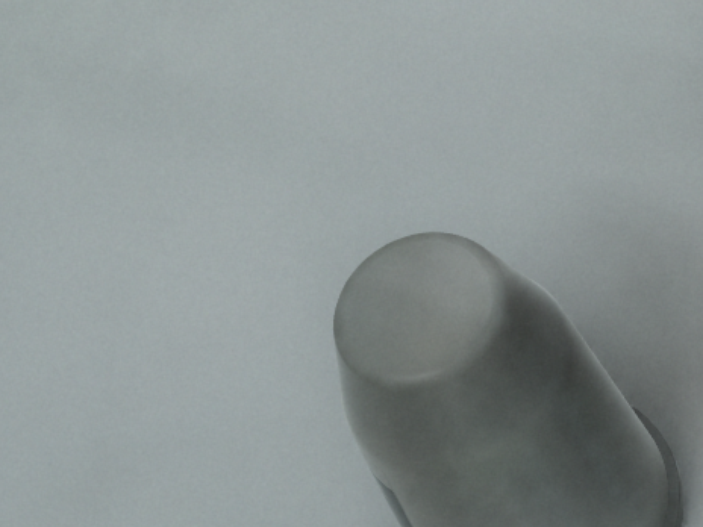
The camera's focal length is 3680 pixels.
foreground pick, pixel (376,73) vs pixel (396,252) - Pixel (396,252).
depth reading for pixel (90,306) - 661 mm.
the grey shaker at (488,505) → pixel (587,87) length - 112 mm.
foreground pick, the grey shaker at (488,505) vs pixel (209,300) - The grey shaker at (488,505).
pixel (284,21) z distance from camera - 681 mm.
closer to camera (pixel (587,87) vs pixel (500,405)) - Pixel (500,405).
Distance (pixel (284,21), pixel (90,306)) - 66 mm.
